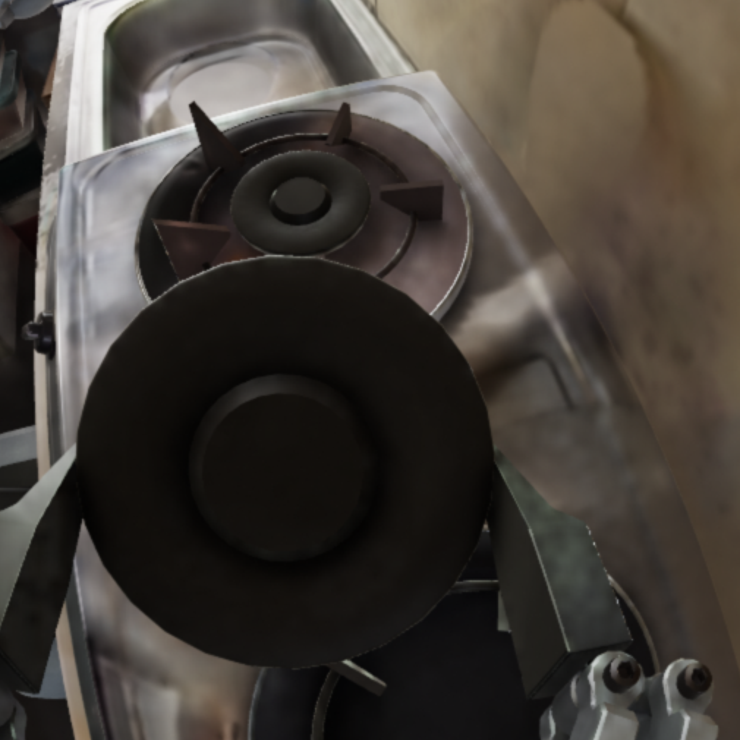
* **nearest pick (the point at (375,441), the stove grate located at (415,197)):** The point at (375,441)
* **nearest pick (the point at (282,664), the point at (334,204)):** The point at (282,664)
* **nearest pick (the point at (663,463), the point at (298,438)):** The point at (298,438)
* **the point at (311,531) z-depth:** 109 millimetres
